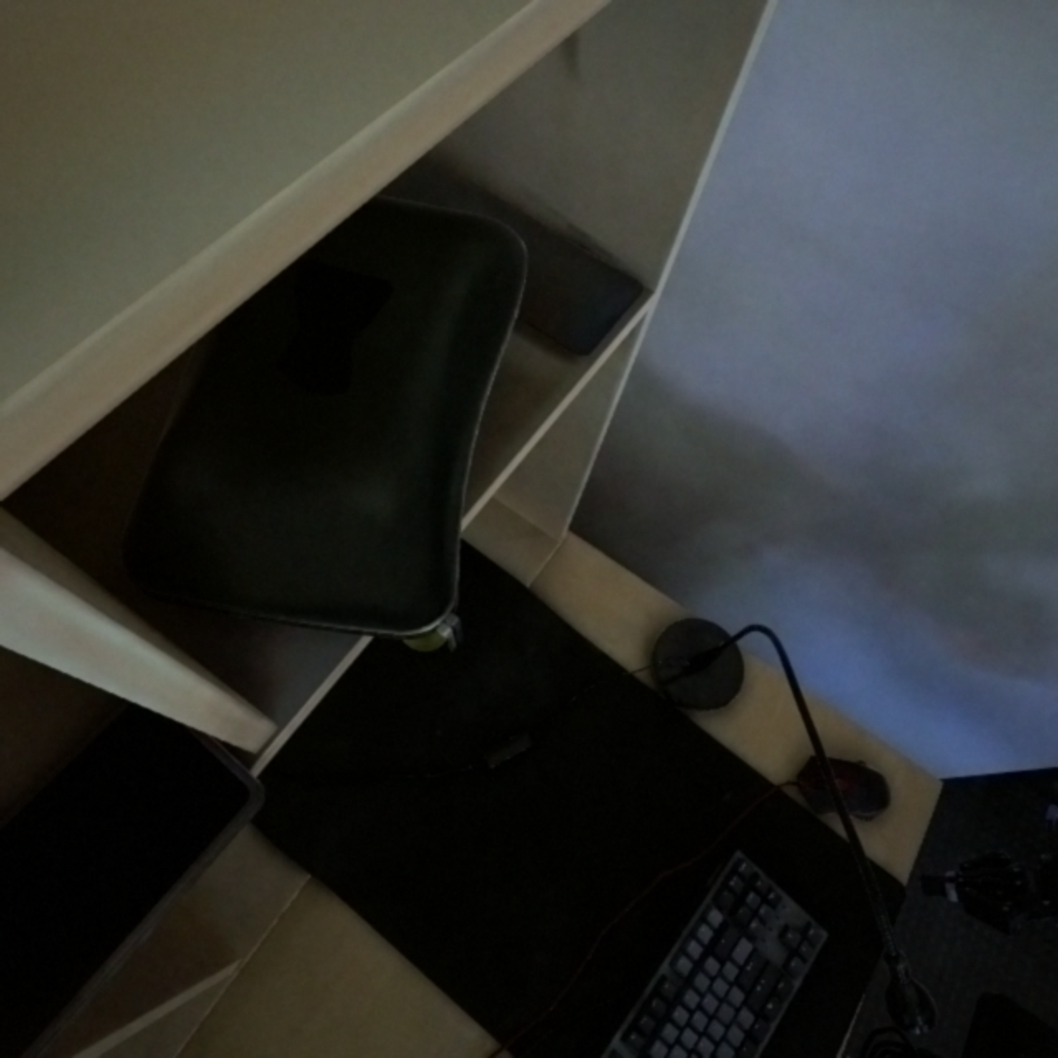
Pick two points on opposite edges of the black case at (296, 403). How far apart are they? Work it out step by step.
Actual size ~ 13.3 cm
Opposite edges: (180, 383), (475, 435)
Size in pixels = sqrt((475 - 180)**2 + (435 - 383)**2) = 300 px
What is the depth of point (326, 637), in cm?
37.8
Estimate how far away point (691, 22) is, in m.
0.356
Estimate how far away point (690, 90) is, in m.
0.382
